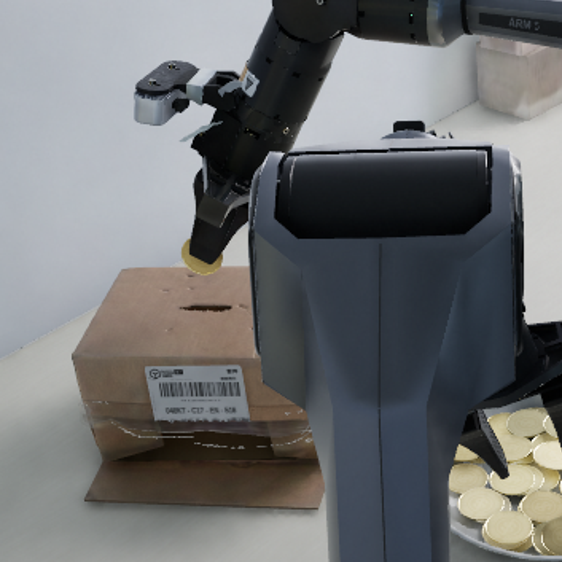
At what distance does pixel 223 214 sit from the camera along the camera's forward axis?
0.858 metres

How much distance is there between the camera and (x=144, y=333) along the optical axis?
38.17 inches

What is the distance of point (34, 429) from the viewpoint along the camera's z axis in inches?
41.74

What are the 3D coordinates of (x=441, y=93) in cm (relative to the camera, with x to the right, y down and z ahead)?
(19.6, -22.9, 147.8)

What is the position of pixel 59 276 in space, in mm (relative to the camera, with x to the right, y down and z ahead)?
(-211, -5, 1176)

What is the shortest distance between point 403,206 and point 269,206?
47 millimetres

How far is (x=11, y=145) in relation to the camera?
1096 millimetres

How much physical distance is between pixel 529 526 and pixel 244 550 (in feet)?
0.678

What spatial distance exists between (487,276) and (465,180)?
3.7 cm

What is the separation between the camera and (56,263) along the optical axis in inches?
46.03

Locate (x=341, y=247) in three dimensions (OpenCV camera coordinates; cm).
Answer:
(2.0, -1.1, 41.3)

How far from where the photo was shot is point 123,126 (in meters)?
1.171

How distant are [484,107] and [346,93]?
231 mm

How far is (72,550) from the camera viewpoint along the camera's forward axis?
924mm

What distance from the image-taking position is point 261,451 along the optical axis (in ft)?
3.238

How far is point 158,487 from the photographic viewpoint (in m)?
0.965
